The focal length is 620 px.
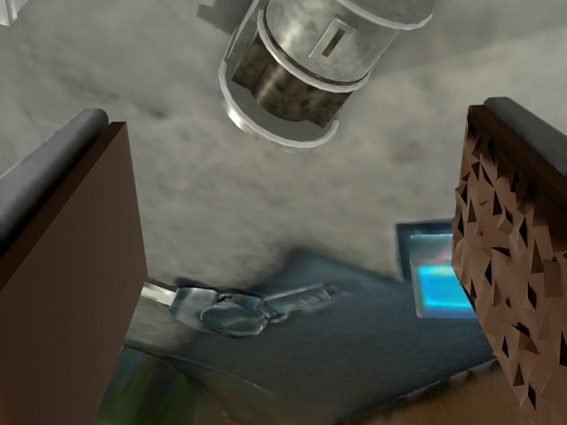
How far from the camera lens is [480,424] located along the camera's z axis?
0.22 meters

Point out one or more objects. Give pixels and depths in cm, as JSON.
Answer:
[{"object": "keys", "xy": [221, 311], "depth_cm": 22.1}]

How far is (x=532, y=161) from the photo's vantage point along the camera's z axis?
6.4 centimetres

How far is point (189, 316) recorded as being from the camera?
8.96 inches

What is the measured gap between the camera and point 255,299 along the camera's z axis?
8.63 inches

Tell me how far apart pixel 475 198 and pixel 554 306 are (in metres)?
0.03

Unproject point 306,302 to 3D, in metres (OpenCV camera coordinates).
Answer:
(0.008, 0.031, 0.211)

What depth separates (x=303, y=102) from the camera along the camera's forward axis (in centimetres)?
12.3

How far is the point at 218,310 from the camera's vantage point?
0.22m

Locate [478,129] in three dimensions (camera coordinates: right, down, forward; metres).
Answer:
(0.025, -0.011, 0.080)

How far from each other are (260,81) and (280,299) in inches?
4.17

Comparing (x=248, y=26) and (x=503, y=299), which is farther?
(x=248, y=26)

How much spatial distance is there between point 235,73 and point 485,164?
0.213 feet

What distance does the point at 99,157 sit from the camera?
0.07m

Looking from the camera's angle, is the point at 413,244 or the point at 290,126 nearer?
the point at 290,126

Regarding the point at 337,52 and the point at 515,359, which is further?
the point at 337,52

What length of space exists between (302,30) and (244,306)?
128 millimetres

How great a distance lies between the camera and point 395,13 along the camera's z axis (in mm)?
102
